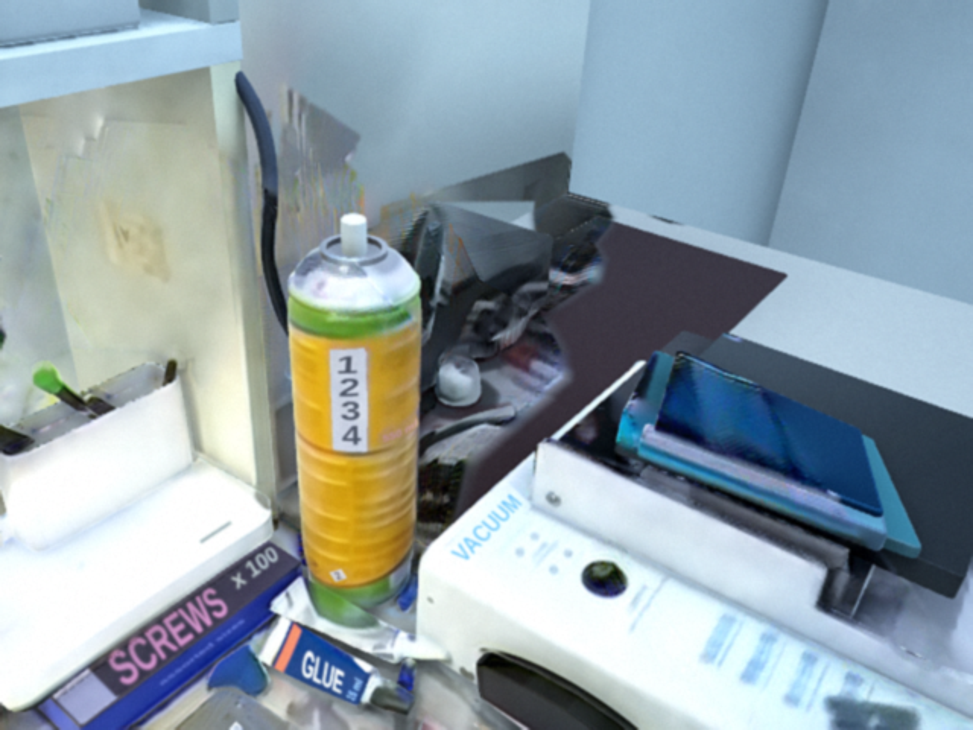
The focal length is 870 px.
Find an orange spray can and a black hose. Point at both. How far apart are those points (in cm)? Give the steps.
Orange spray can: pixel (356, 428), depth: about 42.5 cm
Black hose: pixel (256, 111), depth: about 40.9 cm
Offset in the image plane: about 15.6 cm
Depth offset = 42.5 - 40.9 = 1.6 cm
Total distance = sqrt(offset in the image plane^2 + depth offset^2) = sqrt(15.6^2 + 1.6^2) = 15.7 cm
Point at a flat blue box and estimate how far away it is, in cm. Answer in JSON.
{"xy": [186, 650], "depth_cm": 43.8}
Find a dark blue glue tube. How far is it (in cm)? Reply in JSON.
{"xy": [326, 662], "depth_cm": 44.4}
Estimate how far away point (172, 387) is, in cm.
48.0
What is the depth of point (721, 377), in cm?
45.8
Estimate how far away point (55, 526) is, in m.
0.450
